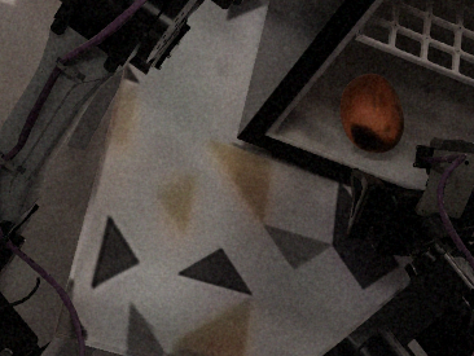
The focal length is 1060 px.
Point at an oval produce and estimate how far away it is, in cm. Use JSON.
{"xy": [373, 108], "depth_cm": 119.1}
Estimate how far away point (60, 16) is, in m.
0.822
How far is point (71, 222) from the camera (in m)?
1.946
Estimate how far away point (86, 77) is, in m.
0.838
